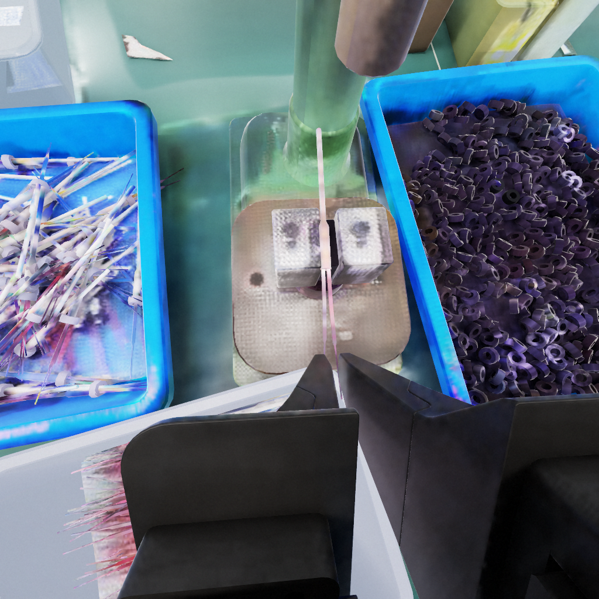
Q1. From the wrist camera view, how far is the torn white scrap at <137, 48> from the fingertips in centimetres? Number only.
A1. 33.0

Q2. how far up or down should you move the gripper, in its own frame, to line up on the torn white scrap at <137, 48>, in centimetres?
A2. up: 21.3

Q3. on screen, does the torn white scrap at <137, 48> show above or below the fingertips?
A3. above

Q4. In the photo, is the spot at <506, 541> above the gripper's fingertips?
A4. no

